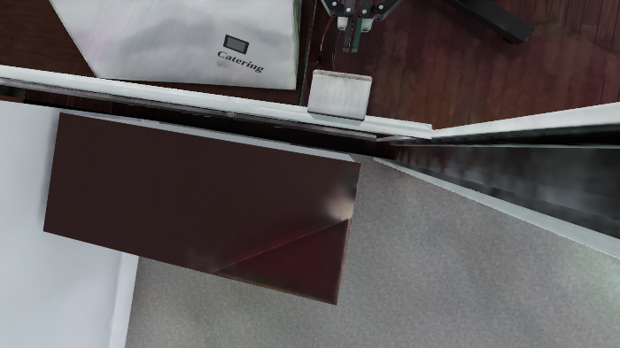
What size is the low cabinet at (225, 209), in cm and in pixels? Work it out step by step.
Physical size ≈ 91.3 cm
Edges: (50, 179), (349, 231)
Size in pixels = √((349 - 50)² + (231 - 179)²) = 303 px
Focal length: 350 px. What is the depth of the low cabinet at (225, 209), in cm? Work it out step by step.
Distance = focal length · physical size / size in pixels = 350 · 91.3 / 303 = 105.5 cm
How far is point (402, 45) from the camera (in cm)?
152.0
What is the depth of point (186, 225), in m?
1.00
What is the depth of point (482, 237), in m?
1.45
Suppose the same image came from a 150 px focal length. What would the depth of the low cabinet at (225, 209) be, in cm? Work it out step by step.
Distance = focal length · physical size / size in pixels = 150 · 91.3 / 303 = 45.2 cm
